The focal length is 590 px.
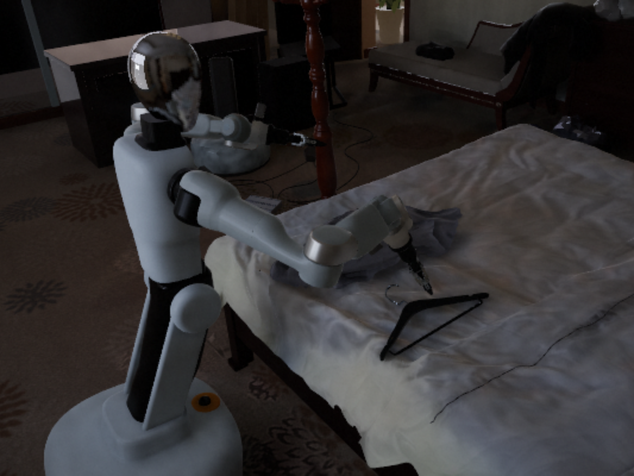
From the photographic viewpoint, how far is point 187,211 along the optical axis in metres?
1.36

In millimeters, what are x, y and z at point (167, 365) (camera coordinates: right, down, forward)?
(-427, 365, 1694)

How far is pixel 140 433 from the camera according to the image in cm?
173.8

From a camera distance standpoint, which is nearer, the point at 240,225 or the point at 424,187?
the point at 240,225

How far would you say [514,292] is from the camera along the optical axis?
181.8cm

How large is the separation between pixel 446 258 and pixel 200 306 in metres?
0.87

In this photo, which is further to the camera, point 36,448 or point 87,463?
point 36,448

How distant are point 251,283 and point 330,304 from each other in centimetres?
33.6

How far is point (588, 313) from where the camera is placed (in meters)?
1.61

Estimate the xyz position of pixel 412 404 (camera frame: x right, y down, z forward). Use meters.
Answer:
(0.235, 0.409, 1.443)

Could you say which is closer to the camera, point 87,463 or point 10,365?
point 87,463

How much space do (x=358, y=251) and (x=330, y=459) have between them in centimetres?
100.2

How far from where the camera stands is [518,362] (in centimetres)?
150.7

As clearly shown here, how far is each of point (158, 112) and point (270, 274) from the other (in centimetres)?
70.7

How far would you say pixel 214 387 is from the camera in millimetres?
2377

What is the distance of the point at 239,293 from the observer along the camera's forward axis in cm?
214.6

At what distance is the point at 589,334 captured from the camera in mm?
1546
